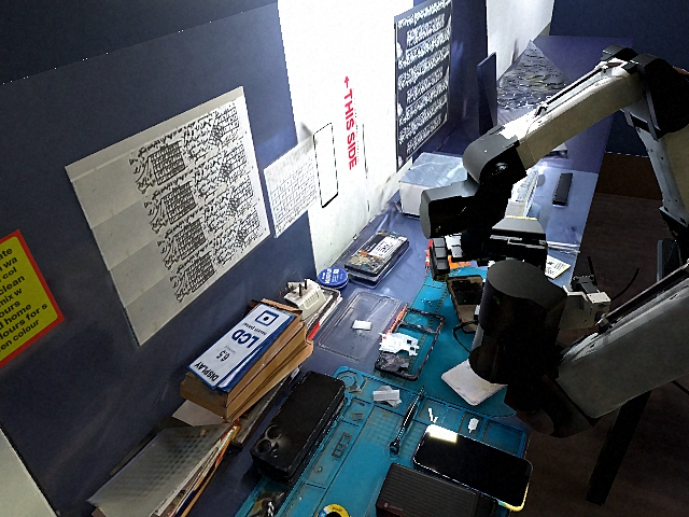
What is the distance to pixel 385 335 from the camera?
842 mm

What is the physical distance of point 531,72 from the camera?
1.940 metres

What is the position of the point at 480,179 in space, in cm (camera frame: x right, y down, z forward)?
(19.0, -11.0, 69.8)

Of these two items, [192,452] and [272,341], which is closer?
[192,452]

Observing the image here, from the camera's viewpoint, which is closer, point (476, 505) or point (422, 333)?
point (476, 505)

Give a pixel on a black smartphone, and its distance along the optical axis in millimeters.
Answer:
(445, 460), 646 millimeters

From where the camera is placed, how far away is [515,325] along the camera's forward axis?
47.1 cm

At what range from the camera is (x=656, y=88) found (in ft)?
2.148

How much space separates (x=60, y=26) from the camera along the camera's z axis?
1.495ft

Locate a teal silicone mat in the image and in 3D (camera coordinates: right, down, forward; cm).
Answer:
(441, 355), at (15.7, 15.7, 80.8)

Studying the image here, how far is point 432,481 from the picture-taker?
0.606m

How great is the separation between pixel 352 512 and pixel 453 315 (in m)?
0.392

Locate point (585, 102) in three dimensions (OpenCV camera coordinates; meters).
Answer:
(0.324, -0.209, 0.674)

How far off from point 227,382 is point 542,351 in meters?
0.387

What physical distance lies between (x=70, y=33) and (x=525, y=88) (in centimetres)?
163.1

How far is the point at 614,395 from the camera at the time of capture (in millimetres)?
413

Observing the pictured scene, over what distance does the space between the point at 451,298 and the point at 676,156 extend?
0.411 m

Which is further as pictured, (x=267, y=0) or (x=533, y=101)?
(x=533, y=101)

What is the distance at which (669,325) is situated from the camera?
355 mm
